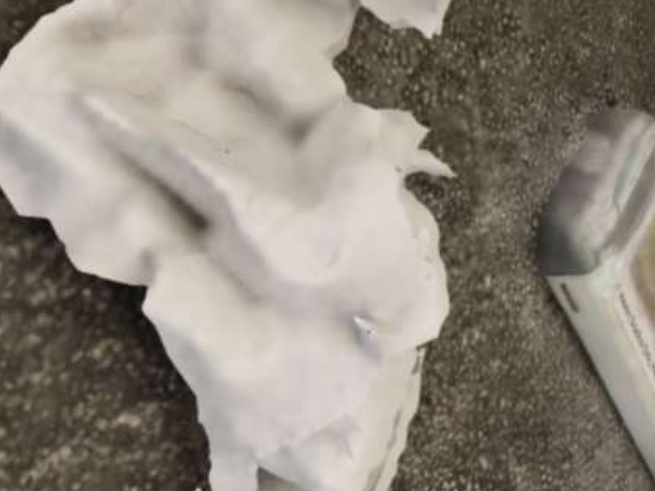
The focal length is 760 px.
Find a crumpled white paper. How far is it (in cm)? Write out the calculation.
Pixel: (95, 120)
Endpoints: (53, 227), (437, 246)
Apparent size = sqrt((437 - 53)**2 + (246 - 227)**2) = 384 px
Actual size ~ 6.6 cm
Distance from the camera = focal length * actual size / apparent size = 760 * 6.6 / 384 = 13.1 cm
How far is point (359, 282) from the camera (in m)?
0.116
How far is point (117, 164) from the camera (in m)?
0.135
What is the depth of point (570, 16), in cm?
29.1
